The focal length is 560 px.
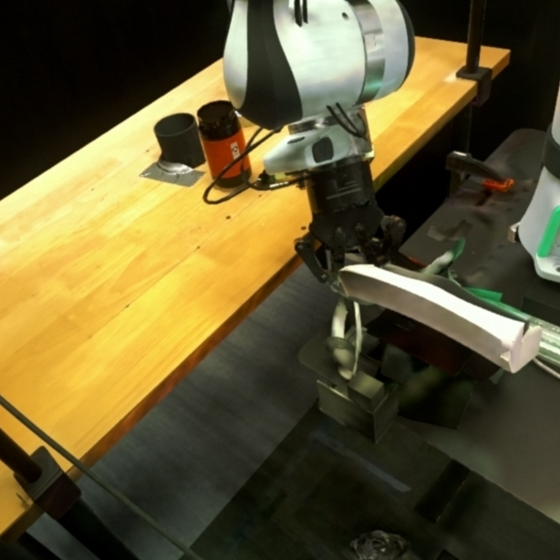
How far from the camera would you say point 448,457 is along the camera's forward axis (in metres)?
1.452

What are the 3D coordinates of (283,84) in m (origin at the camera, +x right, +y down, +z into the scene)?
(0.003, -0.165, 0.481)

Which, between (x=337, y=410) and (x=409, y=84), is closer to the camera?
(x=337, y=410)

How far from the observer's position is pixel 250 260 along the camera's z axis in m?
0.823

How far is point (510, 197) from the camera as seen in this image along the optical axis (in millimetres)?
856

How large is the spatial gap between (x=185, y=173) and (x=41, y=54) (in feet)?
1.630

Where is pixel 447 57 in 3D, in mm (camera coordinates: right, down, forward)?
(342, -455, 1170)

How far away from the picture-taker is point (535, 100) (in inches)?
53.39

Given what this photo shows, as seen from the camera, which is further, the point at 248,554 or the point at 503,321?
the point at 248,554

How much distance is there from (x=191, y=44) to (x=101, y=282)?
3.257ft

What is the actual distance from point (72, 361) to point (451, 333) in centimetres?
49.9

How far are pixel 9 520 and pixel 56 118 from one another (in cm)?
99.4

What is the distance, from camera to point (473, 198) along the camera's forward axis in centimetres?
86.9

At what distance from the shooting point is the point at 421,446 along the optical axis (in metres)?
1.485

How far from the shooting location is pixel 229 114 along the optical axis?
0.880 m

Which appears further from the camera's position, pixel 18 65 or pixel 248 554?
pixel 248 554

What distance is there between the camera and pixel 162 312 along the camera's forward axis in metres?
0.775
